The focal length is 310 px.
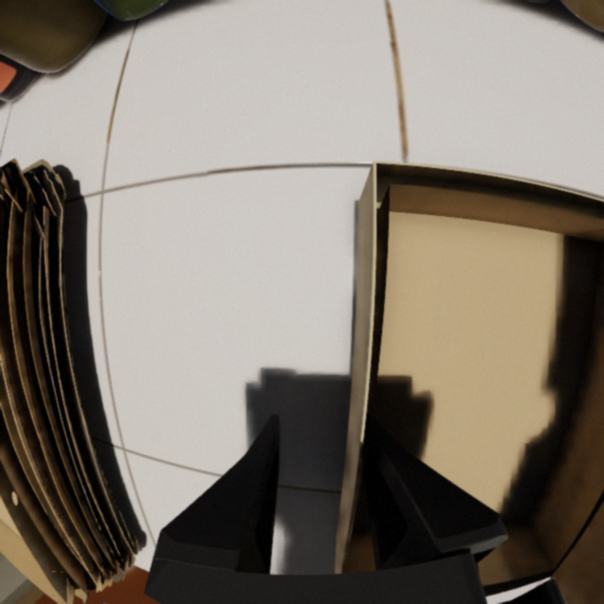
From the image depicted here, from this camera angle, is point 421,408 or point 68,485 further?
point 68,485

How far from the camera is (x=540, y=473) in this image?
0.149 m

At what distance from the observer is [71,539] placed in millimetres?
144

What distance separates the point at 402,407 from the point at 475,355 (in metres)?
0.049

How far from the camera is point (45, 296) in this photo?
0.185 metres

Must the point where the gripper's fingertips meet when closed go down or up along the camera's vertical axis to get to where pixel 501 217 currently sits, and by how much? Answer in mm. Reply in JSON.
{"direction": "up", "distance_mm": 92}

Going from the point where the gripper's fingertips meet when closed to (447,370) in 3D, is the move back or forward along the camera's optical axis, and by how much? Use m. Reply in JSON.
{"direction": "forward", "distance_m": 0.028}

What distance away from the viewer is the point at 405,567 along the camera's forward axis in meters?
0.044

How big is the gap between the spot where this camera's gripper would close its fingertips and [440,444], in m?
0.086

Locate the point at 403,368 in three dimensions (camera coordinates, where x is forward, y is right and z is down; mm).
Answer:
(158, 54, 35)

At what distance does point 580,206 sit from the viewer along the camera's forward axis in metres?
0.094

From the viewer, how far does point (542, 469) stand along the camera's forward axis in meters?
0.148

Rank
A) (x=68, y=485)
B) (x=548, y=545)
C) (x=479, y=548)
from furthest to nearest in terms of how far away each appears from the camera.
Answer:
(x=68, y=485) → (x=548, y=545) → (x=479, y=548)

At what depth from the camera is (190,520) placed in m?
0.057

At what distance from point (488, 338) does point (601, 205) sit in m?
0.092

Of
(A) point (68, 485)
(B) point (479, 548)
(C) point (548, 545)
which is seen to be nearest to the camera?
(B) point (479, 548)

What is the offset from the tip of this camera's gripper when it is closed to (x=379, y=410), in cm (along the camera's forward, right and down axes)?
(3.6, 3.5, 0.8)

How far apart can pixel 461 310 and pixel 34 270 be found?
11.52 inches

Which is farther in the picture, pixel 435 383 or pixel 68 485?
pixel 68 485

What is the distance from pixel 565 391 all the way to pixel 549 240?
0.095m

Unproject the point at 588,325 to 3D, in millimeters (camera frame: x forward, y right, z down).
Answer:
(135, 176, 14)

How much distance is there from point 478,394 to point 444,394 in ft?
0.070

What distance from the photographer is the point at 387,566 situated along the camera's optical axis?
0.075 meters

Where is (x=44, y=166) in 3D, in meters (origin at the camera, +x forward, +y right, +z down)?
(0.168, -0.199, -0.105)

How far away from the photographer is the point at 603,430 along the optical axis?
0.353 ft

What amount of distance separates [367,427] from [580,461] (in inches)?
6.08

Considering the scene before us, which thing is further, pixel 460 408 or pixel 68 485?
pixel 68 485
